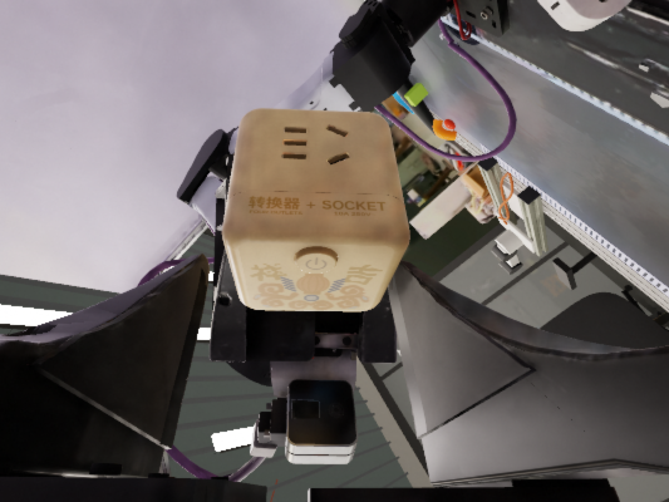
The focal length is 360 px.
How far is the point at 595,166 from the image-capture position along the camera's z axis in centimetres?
47.0

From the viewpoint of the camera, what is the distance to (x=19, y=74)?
0.51 metres

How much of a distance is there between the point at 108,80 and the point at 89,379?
69.2 centimetres

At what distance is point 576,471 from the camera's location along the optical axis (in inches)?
2.22

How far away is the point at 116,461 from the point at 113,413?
0.01 meters

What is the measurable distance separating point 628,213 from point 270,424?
0.54m

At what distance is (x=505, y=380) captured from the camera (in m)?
0.07

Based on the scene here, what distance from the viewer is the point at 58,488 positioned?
2.5 centimetres

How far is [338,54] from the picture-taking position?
41.8cm

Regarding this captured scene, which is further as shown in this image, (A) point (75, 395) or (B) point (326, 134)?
(B) point (326, 134)

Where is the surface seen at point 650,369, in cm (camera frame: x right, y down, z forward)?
(3.7, 1.4, 4.4)

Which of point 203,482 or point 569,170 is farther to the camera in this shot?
point 569,170

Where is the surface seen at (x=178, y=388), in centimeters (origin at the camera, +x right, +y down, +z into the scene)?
(-5.3, 4.6, 11.6)

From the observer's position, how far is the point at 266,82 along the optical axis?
2.404ft

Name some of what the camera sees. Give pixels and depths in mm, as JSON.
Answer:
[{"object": "tan cube socket adapter", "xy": [318, 188], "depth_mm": 107}]

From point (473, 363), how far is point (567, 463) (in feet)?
0.09

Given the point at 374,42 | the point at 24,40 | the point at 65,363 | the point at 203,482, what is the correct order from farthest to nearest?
the point at 24,40 > the point at 374,42 > the point at 65,363 > the point at 203,482

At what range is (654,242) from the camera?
50.2cm
